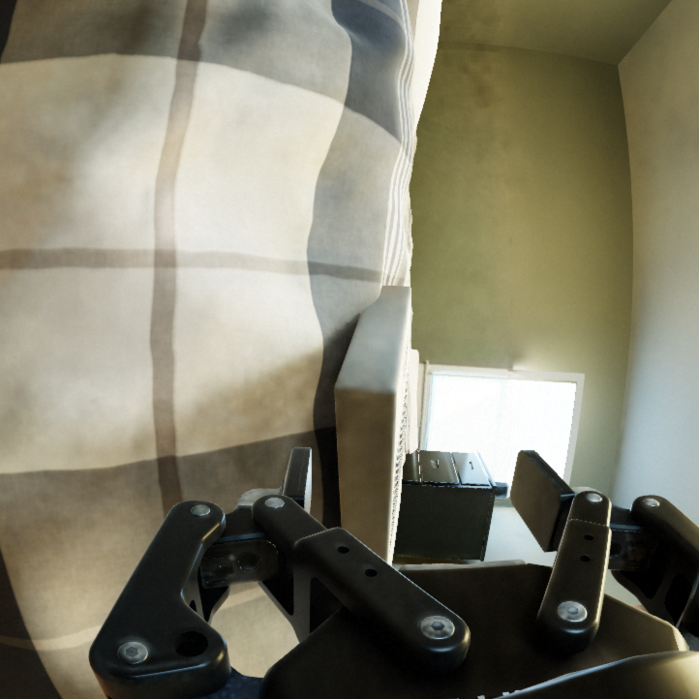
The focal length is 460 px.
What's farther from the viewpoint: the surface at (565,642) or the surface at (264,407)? the surface at (264,407)
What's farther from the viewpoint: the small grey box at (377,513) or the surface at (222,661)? the small grey box at (377,513)
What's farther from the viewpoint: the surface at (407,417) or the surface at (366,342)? the surface at (407,417)
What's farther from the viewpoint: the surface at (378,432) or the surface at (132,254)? the surface at (378,432)
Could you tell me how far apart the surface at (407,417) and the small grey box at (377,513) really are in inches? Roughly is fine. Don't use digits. twenty-three inches
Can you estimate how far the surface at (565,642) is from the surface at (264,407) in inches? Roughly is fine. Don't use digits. six inches
